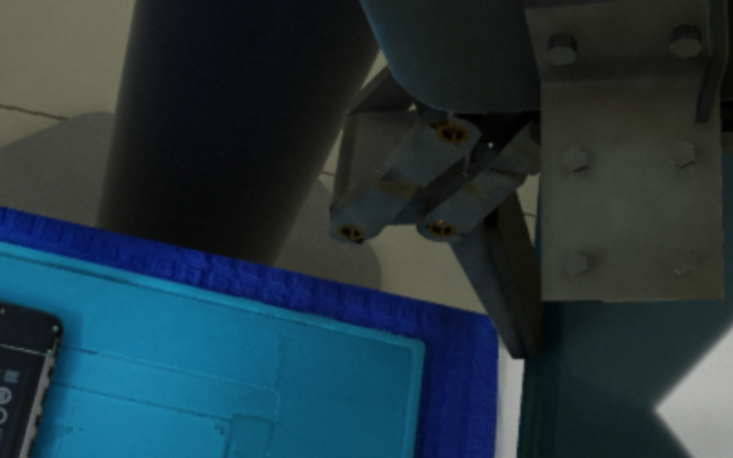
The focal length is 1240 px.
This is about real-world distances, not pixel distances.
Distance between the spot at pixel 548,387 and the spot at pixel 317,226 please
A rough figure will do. ~120 cm
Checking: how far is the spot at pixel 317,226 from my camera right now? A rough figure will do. ~150 cm
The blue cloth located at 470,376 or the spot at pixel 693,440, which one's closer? The spot at pixel 693,440
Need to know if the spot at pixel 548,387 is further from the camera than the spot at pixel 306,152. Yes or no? No
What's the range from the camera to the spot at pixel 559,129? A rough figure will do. ~19 cm
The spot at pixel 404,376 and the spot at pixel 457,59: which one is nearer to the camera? The spot at pixel 457,59
